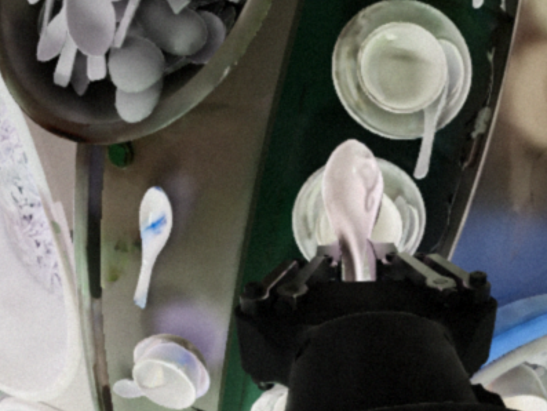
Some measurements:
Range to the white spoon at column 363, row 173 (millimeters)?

215 millimeters

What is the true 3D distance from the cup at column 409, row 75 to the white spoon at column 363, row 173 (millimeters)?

141 millimeters

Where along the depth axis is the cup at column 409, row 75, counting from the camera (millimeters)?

296 millimeters

